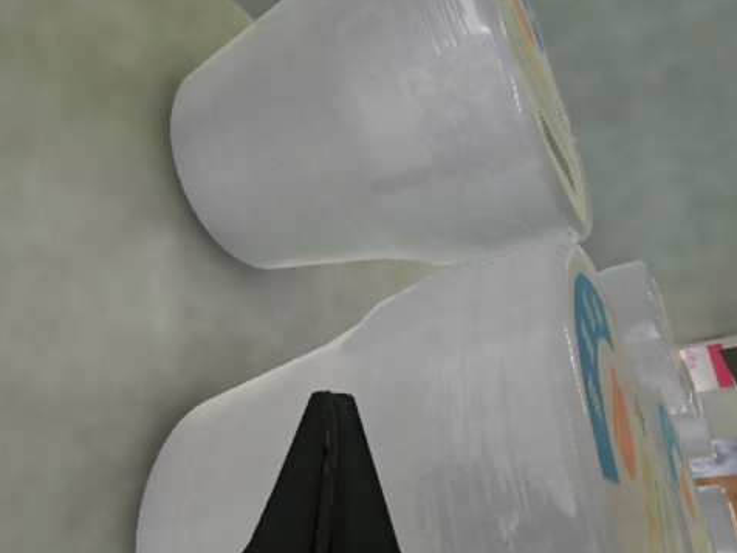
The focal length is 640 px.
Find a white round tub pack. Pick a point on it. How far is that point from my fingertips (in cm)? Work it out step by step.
Where the fingertips would meet: pixel (326, 423), depth ≈ 10.8 cm
White round tub pack: pixel (437, 8), depth ≈ 17.9 cm
Forward = object depth − fingertip depth = 17.9 − 10.8 = 7.1 cm
Right of the fingertips ≈ 2.9 cm
Down from the fingertips ≈ -9.3 cm
Distance = √(forward² + right² + down²) = √(7.1² + 2.9² + (-9.3)²) = 12.1 cm
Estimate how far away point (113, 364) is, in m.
0.199
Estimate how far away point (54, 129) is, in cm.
20.5
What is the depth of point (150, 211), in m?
0.234
